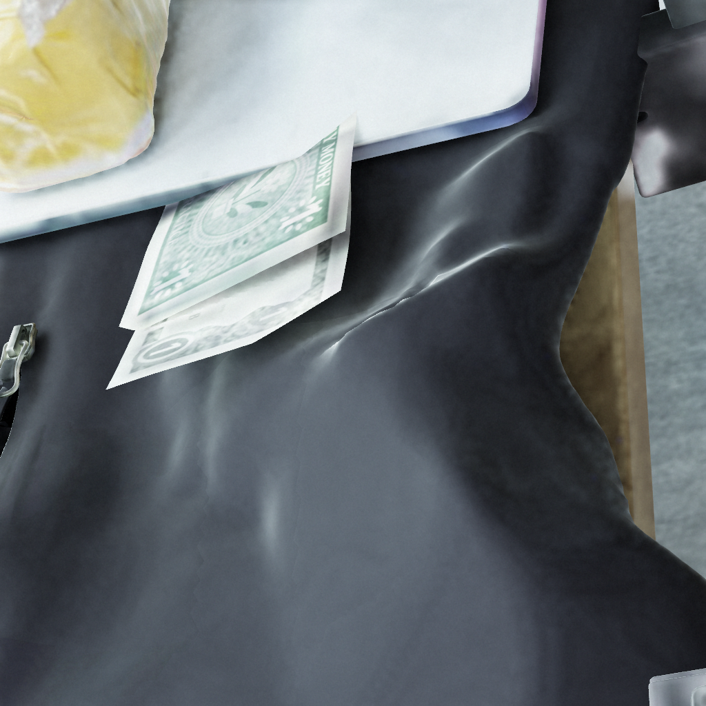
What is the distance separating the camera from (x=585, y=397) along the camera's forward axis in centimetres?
43.6

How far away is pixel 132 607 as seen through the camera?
1.380 ft

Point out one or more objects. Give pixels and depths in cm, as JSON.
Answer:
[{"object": "dollar bills", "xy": [296, 232], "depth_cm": 46.9}]

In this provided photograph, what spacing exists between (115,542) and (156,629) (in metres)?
0.04

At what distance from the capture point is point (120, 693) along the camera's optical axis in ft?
1.31

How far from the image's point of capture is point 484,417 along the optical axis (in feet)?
1.24

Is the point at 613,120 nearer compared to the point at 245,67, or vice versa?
the point at 613,120

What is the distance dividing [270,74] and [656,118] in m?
0.12

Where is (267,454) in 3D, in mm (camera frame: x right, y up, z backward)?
(-21, -25, -420)

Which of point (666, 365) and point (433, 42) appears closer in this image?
point (433, 42)

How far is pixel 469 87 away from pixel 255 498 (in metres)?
0.14

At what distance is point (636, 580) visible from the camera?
345 millimetres

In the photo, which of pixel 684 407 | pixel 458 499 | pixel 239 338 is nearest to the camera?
pixel 458 499

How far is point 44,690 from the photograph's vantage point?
16.18 inches

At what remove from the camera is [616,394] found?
43.3 centimetres

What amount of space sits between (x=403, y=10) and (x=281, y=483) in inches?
7.36

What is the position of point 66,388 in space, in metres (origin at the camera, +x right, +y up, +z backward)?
(-0.081, -0.010, -0.492)

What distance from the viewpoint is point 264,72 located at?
0.54m
